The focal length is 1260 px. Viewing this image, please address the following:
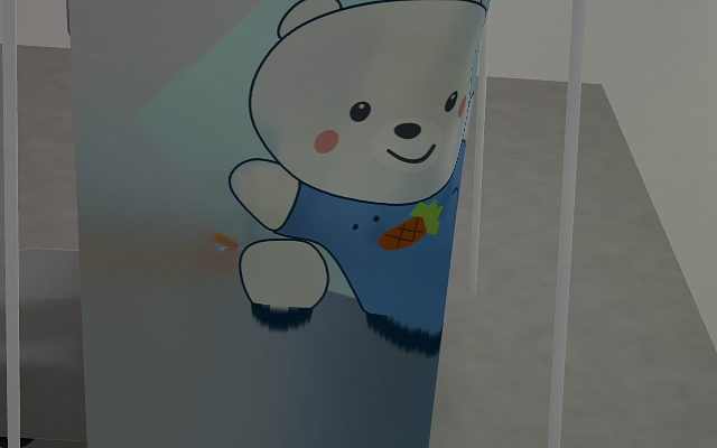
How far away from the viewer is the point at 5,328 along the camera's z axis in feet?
8.847

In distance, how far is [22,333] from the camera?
8.813ft

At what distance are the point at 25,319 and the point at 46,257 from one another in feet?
0.897

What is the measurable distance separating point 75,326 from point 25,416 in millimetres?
214

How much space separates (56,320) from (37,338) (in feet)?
0.253

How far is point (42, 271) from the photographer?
2.913 meters

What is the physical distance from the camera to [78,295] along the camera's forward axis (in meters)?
2.835

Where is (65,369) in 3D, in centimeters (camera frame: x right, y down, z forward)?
(-60.5, 29.9, 261.0)

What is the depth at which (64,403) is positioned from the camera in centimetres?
265.0

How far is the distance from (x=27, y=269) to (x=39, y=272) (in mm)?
33

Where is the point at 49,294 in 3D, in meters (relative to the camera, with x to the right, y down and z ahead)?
(-0.691, 0.157, 2.831)

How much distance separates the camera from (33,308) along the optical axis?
9.099 feet

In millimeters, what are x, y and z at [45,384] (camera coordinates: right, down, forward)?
(-650, 334, 2627)

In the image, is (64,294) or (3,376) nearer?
(3,376)

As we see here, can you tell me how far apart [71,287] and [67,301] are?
6.2 cm

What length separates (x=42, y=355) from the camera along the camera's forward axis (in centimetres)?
261.9

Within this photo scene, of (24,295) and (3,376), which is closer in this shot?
(3,376)

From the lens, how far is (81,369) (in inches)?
102.77

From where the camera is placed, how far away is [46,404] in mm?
2651

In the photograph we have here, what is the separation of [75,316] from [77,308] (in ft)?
0.106
